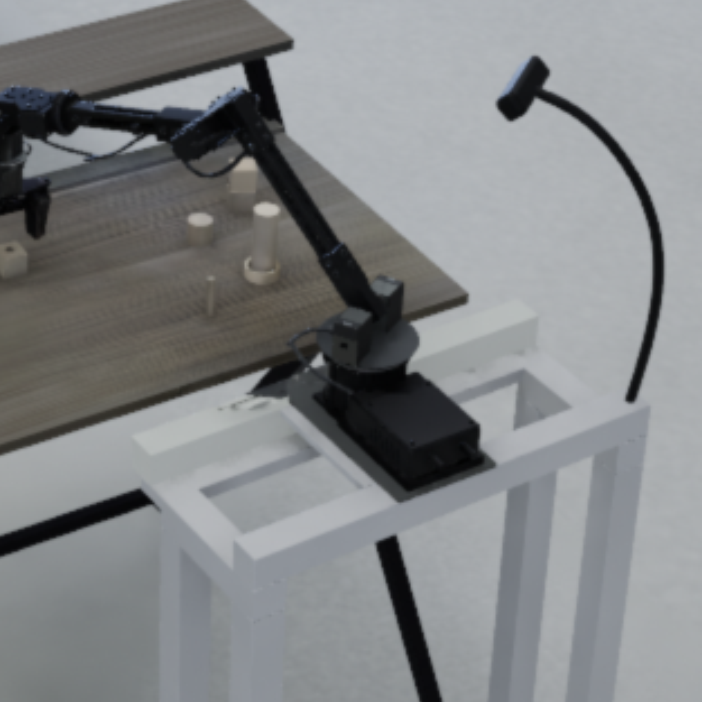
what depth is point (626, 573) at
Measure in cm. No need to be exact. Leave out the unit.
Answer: 307
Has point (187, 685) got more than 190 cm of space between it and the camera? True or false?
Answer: true
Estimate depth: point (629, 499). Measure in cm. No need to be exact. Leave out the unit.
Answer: 301
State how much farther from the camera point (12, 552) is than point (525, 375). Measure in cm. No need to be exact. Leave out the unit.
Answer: 57
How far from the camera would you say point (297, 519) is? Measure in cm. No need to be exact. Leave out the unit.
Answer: 275
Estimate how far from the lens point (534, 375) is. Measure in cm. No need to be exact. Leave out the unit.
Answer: 305
